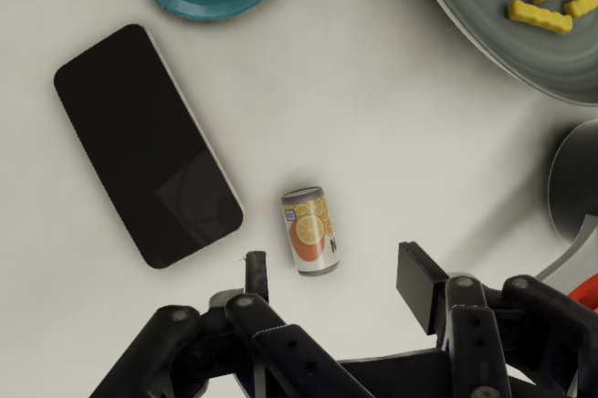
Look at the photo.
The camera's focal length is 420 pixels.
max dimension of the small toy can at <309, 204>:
6 cm
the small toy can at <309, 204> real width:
3 cm
